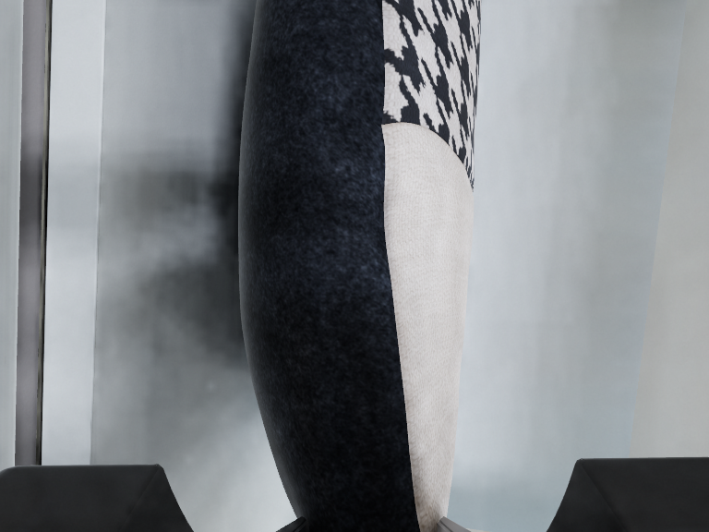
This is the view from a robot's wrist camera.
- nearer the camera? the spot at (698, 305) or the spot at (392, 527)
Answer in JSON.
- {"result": "spot at (392, 527)"}
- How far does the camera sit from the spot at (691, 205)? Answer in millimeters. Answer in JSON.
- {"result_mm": 502}
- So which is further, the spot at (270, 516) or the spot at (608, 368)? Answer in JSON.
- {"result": "spot at (608, 368)"}
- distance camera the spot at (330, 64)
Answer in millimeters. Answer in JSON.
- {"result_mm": 137}
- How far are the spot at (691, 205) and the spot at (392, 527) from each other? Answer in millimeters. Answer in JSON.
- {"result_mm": 551}
